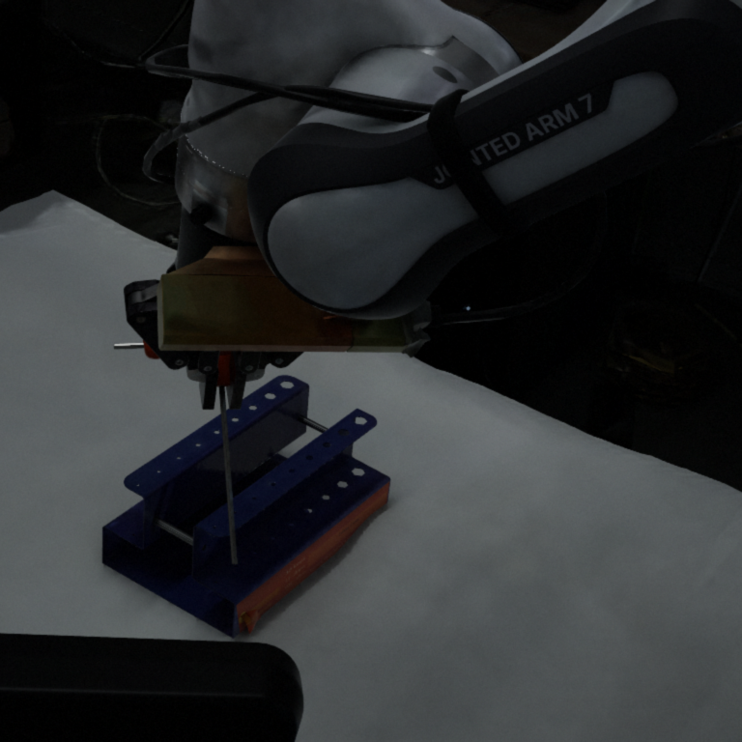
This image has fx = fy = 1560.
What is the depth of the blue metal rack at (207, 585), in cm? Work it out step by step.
Actual span ≈ 13.5 cm
Edge pixels: (187, 435), (313, 571)
Span in the image = √((313 − 187)² + (571 − 435)²) = 185 px
Depth = focal length × actual span / span in the image = 1560 × 13.5 / 185 = 113.8 cm
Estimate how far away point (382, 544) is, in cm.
117.4
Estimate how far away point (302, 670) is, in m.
1.066
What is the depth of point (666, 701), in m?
1.059
